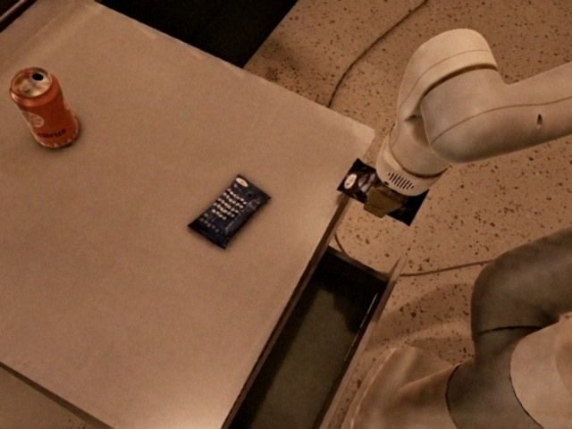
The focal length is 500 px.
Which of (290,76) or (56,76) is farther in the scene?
(290,76)

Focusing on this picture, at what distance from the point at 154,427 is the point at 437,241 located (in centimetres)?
134.7

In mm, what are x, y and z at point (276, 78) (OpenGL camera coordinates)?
(-39, 560, -2042)

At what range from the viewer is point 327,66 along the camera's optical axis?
2100mm

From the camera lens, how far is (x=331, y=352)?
1195 mm

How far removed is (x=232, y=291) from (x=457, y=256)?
1230 mm

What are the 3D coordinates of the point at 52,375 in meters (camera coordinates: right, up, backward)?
(-0.300, -0.207, -0.637)

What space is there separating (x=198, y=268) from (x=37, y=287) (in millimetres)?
220

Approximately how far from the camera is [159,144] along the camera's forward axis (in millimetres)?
817

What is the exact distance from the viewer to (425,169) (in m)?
0.555

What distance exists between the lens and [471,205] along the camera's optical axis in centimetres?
184.5

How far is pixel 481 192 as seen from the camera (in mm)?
1876

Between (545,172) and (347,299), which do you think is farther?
(545,172)

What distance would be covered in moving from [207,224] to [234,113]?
0.225 m

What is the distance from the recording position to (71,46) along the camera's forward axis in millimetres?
897

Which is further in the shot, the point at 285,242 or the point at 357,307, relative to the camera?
the point at 357,307

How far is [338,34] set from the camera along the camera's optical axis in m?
2.196
